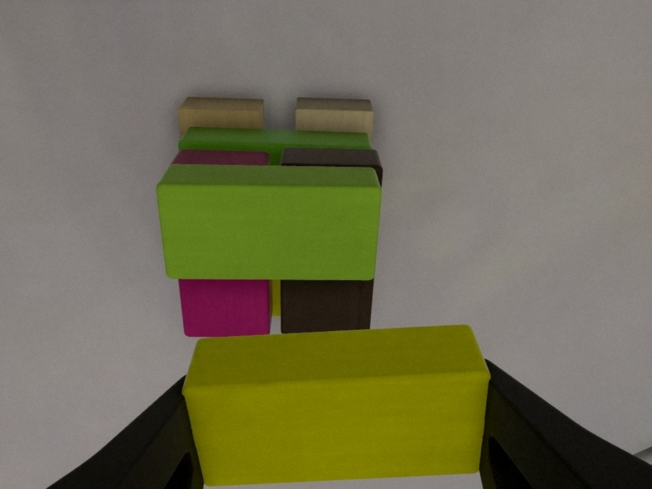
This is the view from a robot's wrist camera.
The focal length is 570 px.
Query: In terms of distance from the camera, does the long yellow block at x=285, y=403 exceed the long light green block at x=254, y=244?
Result: No.
Query: When you look at this picture and think about how far things are from the camera, which would you say is nearer, pixel x=102, y=81 or pixel x=34, y=256?
Result: Pixel x=102, y=81.
Query: Compare pixel x=388, y=204 with pixel x=184, y=128: which one is closer to the camera?
Result: Pixel x=184, y=128.
Query: Which is farther out, pixel x=506, y=120 or pixel x=251, y=465?
Result: Pixel x=506, y=120.
Query: If you stretched a string from the long yellow block at x=285, y=403 straight to the long light green block at x=254, y=244, how long would it be?
Result: ~5.3cm.
Query: the depth at pixel x=53, y=1?
Result: ~17.2cm.
Query: Measure the straight-line distance from pixel x=34, y=256 to pixel x=251, y=465.
Result: ~14.8cm.
